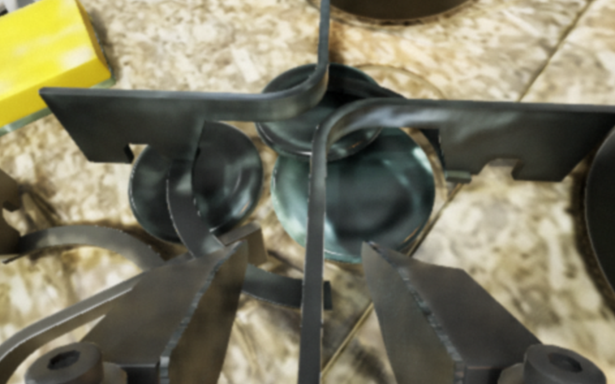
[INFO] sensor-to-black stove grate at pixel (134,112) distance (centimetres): 13.9
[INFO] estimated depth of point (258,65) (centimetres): 23.0
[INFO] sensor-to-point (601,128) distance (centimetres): 13.4
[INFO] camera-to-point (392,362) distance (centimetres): 6.6
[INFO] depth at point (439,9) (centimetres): 22.4
